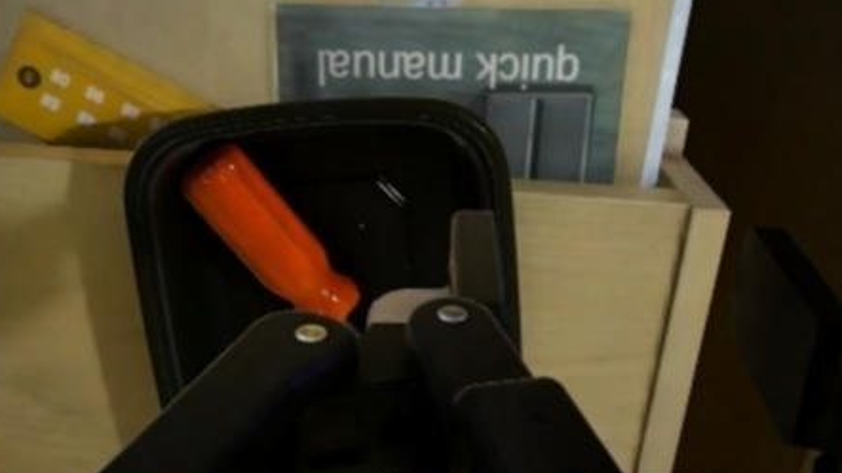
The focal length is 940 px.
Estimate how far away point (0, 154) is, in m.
0.390
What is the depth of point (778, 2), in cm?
61.8
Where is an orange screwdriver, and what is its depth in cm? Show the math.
Pixel: (215, 179)
Edge pixels: (252, 271), (305, 226)
Size in the image = sqrt((305 - 252)^2 + (271 - 226)^2) = 70 px
Real size ≈ 2.8 cm
Distance = focal length * real size / size in the image = 940 * 2.8 / 70 = 37.6 cm
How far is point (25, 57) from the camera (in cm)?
40.8
